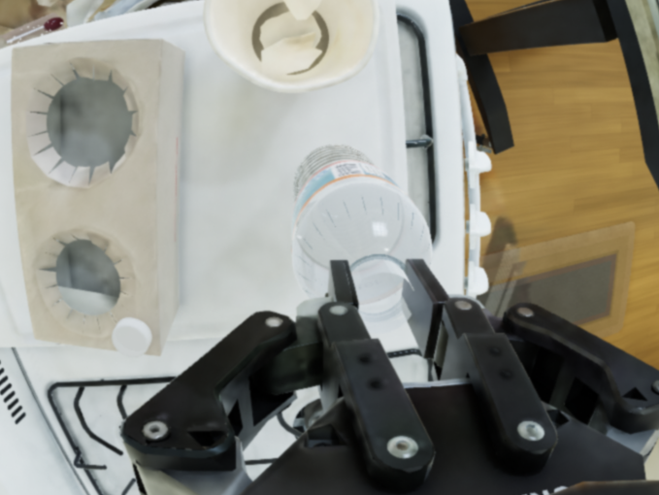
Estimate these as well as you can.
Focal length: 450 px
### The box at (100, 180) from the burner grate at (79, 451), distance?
About 419 mm.

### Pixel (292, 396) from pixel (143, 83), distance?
About 210 mm.

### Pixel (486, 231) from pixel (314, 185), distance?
About 304 mm.

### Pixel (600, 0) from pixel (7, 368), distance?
About 965 mm.

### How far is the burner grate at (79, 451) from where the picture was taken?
That's 474 mm.

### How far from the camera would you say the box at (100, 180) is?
Estimated at 256 mm.

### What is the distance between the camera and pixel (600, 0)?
542 mm from the camera.

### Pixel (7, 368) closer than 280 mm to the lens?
No

